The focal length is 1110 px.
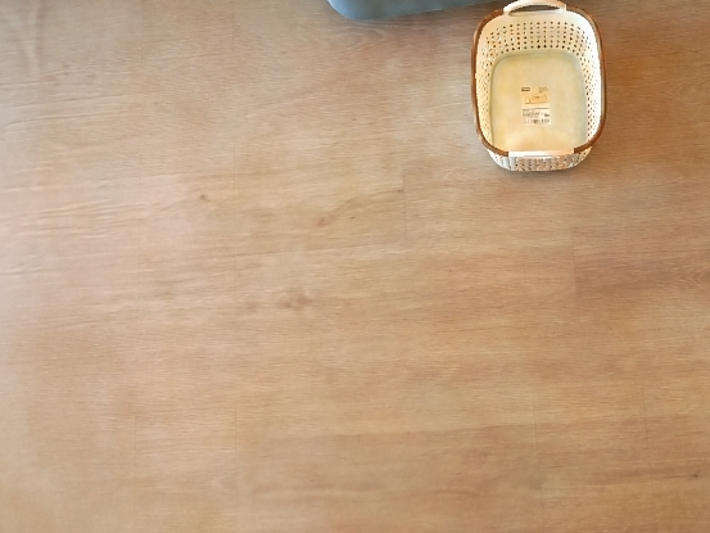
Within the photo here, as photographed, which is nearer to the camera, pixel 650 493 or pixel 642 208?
pixel 650 493

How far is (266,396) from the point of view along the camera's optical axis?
81.47 inches

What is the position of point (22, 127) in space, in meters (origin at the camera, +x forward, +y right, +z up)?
(2.291, -0.686, 0.286)

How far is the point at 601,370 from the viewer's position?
198.7 centimetres

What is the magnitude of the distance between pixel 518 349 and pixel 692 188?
44.4 centimetres

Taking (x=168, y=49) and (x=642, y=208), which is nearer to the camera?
(x=642, y=208)

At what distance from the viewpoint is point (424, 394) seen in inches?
79.72

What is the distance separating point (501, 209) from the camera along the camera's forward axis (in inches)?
82.34

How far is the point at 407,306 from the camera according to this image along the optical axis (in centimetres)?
207.2

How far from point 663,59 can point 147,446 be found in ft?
4.027

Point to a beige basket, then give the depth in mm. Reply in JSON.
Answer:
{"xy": [542, 89], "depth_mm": 2129}

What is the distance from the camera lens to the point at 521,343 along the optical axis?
6.632ft

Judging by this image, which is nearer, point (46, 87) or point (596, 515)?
point (596, 515)

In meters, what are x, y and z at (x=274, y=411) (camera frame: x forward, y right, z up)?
(2.060, -0.151, -0.270)

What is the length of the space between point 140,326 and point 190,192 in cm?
28.4

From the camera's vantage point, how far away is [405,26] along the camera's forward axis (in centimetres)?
221.8

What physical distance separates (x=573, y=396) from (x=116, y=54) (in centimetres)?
115.8

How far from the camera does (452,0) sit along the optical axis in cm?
213.2
